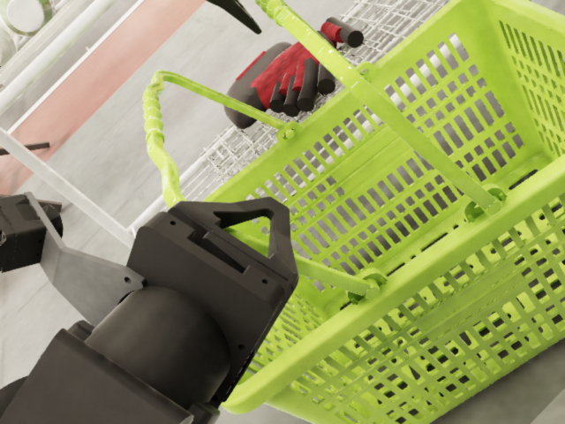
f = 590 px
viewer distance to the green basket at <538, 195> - 334 millimeters
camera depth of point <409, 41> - 528 millimeters
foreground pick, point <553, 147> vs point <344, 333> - point <344, 333>
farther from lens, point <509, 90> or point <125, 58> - point <125, 58>
